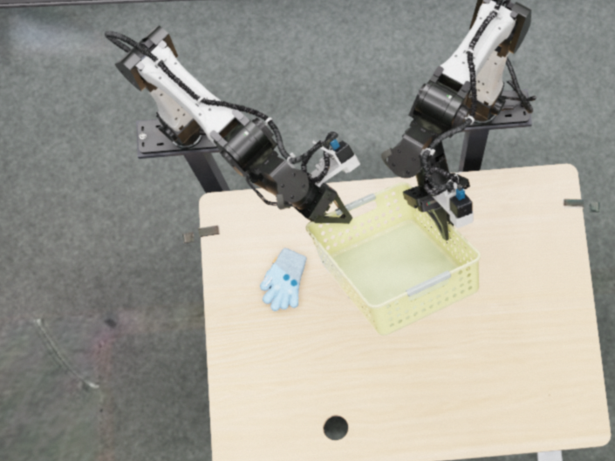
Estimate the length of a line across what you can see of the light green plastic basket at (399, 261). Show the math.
Real size ≈ 22.3 cm
Edges: (337, 283), (454, 228)
Size in the image = √((454 - 337)² + (283 - 228)²) = 129 px
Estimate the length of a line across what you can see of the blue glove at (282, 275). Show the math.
Real size ≈ 13.3 cm
Edges: (276, 310), (287, 248)
Size in the image = √((287 - 276)² + (310 - 248)²) = 63 px
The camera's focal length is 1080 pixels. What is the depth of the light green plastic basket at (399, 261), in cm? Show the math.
Depth = focal length × real size / size in the image = 1080 × 22.3 / 129 = 186.7 cm
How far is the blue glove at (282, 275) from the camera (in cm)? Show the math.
Depth = focal length × real size / size in the image = 1080 × 13.3 / 63 = 228.0 cm
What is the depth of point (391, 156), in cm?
174.1
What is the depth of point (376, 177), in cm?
292.6
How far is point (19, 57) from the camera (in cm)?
297.8
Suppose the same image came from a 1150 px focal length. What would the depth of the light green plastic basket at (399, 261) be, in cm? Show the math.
Depth = focal length × real size / size in the image = 1150 × 22.3 / 129 = 198.8 cm
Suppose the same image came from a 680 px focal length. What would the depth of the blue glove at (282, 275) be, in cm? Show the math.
Depth = focal length × real size / size in the image = 680 × 13.3 / 63 = 143.6 cm
